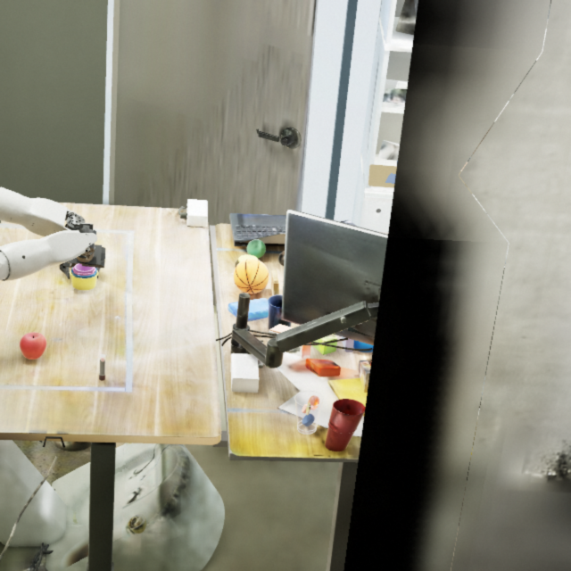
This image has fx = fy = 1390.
Is the distance from the camera to the clear cup at 306,410 smaller than the distance from the camera to the orange toy basketball at 252,273? -> yes
Tell me how far it is between the clear cup at 306,410 and the apple at 29,349. [feet] Digits only. -> 2.7
What's farther from the viewpoint: pixel 42,50 or the red cup at 340,424? -> pixel 42,50
Please give distance of pixel 42,50 from the red cup at 340,424. [feet] Digits only. -> 9.2
